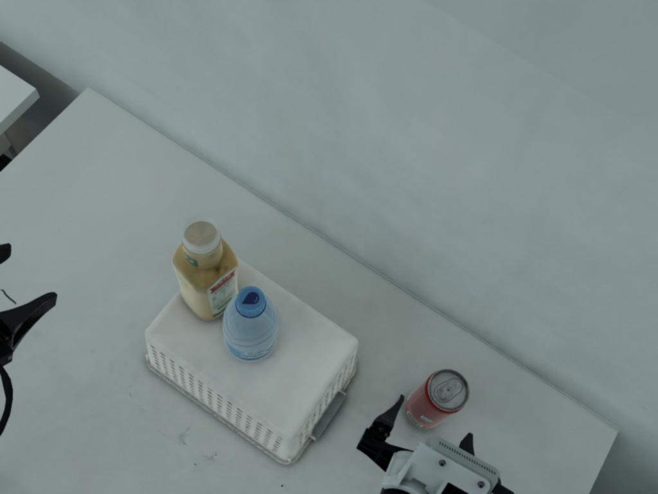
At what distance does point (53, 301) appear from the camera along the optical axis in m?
0.752

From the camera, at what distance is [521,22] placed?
562 millimetres

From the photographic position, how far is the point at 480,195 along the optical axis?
0.783 m

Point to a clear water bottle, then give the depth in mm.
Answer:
(241,345), 813 mm

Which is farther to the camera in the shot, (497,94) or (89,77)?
(89,77)

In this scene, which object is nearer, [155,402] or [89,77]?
[155,402]

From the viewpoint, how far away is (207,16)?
0.815 meters

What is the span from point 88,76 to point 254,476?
682 millimetres

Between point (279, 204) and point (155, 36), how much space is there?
0.321 meters

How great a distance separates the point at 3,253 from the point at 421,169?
18.32 inches

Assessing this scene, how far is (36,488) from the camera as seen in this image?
94.2 centimetres

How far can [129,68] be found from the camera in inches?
41.10

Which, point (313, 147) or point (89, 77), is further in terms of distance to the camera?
point (89, 77)

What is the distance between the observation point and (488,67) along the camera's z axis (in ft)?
2.039

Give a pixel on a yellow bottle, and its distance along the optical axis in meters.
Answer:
(197, 280), 0.786 meters

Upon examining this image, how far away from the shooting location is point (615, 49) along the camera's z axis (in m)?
0.532

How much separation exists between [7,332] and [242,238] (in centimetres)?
46.0

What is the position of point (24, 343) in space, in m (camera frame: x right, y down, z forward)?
(-0.432, 0.136, 1.013)

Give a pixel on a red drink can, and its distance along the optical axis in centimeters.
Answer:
(423, 413), 94.2 centimeters

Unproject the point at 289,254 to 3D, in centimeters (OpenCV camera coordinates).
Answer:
(-6.1, 1.1, 110.6)
